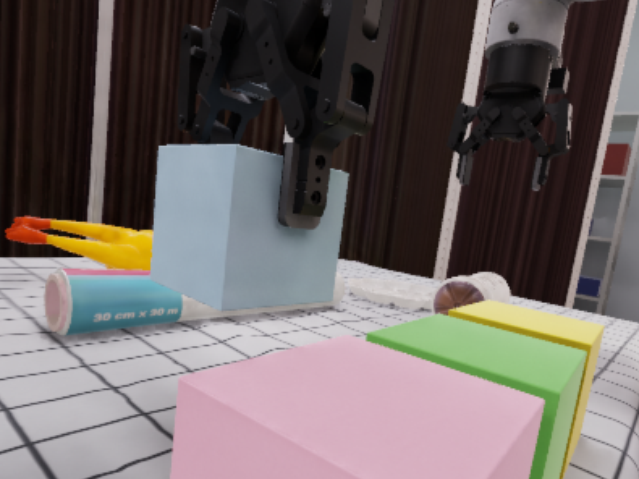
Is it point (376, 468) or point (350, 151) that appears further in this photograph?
point (350, 151)

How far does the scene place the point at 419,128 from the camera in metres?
1.25

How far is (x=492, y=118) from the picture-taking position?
53.1cm

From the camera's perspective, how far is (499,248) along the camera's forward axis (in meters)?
1.35

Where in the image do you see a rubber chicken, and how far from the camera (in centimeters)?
(133, 243), 51.8 centimeters

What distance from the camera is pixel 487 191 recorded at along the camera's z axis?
4.347 ft

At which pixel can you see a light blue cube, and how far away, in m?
[266,262], 0.199 m

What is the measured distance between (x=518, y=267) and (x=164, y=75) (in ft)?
3.88

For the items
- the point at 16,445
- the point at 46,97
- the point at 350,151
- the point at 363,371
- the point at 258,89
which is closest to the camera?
the point at 363,371

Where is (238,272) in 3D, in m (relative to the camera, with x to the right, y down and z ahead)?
(-0.034, 0.016, 0.189)

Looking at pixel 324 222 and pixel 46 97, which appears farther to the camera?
pixel 46 97

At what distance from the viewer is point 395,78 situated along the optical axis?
1213 mm

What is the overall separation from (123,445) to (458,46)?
4.470ft

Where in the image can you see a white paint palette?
(380, 290)

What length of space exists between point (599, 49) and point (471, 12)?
1.533 feet

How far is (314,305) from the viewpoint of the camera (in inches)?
19.22

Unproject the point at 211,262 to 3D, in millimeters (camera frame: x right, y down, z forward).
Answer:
(-47, 12, 191)

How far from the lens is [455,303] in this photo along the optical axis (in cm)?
44.8

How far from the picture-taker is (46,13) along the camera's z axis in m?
0.87
